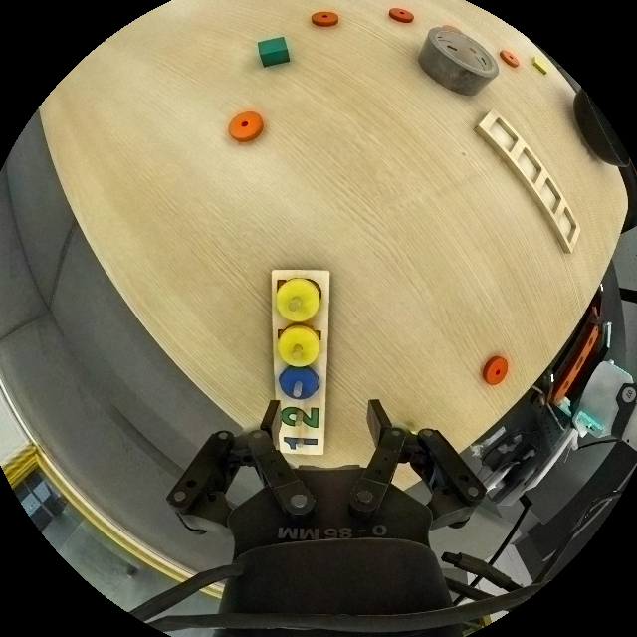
The orange disc at (x=249, y=125): less than 100 mm from camera?
Nope
The yellow ring at (x=289, y=341): less than 430 mm from camera?
Yep
The spot at (x=315, y=228): less than 530 mm from camera?
Yep
The spot at (x=440, y=411): less than 500 mm from camera?
Yep
The spot at (x=506, y=136): less than 80 mm from camera?
Nope
